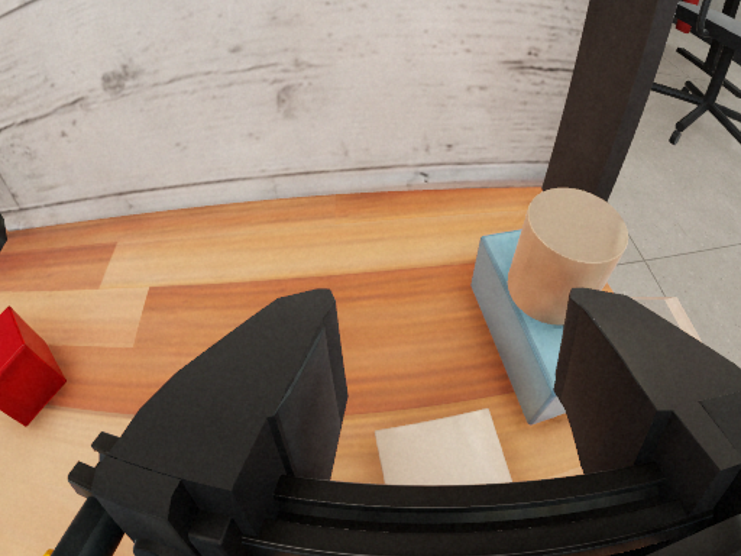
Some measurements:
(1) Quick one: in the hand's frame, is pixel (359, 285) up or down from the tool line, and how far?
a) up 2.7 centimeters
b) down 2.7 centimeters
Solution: b
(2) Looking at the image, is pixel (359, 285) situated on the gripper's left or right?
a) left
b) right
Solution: a
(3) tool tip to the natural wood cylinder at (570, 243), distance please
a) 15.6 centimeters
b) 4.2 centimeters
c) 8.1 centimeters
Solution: b
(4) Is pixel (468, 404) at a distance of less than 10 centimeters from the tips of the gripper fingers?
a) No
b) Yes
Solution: b
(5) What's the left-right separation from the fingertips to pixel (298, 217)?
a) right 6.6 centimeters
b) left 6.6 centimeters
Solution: b
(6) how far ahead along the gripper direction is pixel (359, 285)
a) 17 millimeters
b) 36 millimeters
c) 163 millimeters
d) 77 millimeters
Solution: d
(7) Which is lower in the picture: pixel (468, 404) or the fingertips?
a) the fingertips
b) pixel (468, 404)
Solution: b
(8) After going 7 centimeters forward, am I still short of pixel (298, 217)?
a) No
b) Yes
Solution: b
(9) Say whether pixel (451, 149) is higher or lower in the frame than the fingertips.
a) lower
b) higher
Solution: b
